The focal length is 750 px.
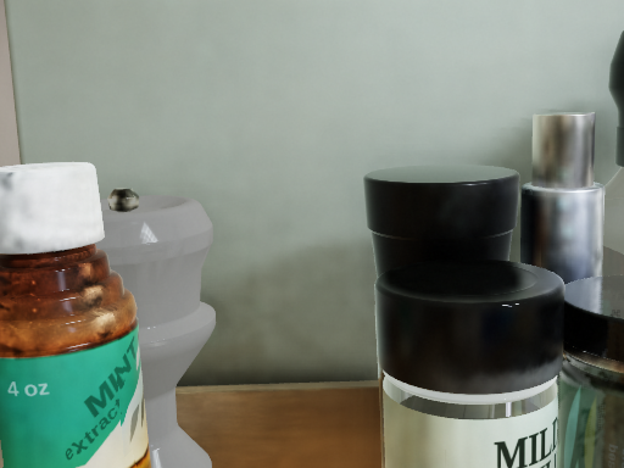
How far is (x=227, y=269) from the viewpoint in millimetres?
309

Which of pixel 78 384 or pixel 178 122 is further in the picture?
pixel 178 122

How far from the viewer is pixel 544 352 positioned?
0.597 feet

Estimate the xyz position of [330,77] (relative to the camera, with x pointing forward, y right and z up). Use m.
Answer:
(0.294, 0.007, 0.062)

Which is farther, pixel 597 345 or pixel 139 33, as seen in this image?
pixel 139 33

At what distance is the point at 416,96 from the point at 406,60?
15mm

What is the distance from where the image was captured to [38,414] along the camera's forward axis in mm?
182

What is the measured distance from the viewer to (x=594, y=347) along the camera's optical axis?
0.187m

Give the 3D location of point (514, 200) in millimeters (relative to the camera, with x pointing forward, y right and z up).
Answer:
(235, 64, 11)

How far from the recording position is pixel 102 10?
11.57 inches

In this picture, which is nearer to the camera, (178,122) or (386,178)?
(386,178)

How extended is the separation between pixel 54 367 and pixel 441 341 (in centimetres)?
9.4

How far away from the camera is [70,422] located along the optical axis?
0.605 feet

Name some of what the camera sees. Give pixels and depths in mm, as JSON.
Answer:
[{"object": "slim silver mill", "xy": [563, 219], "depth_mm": 228}]

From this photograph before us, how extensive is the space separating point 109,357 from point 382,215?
9.4 cm

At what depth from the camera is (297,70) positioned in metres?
0.294

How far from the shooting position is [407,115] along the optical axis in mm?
295

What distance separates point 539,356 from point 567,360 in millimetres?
24
